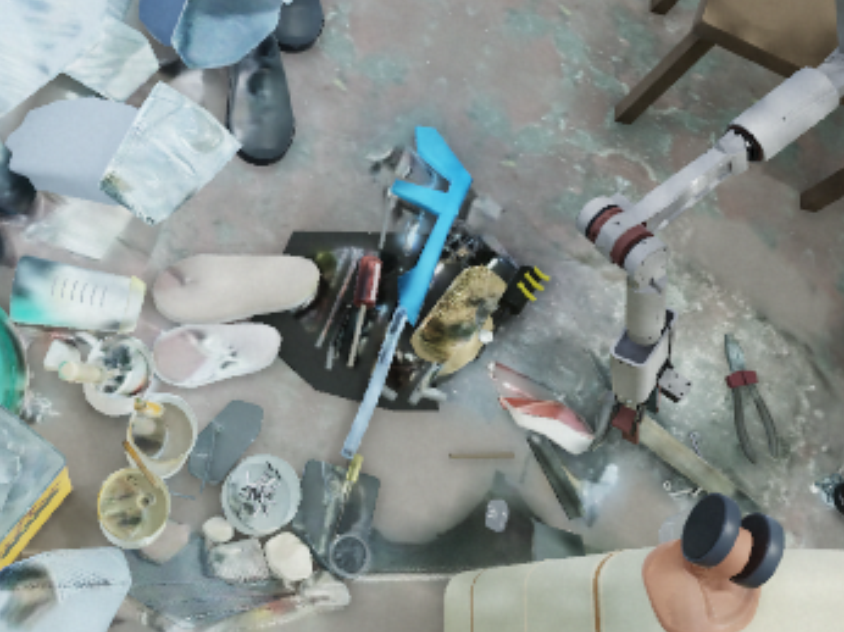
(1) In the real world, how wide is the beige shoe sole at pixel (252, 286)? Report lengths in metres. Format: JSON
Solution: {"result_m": 0.08}
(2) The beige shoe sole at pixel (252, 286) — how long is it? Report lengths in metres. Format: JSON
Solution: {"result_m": 0.19}
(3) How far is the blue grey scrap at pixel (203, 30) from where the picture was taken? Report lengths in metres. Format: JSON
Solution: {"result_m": 1.21}
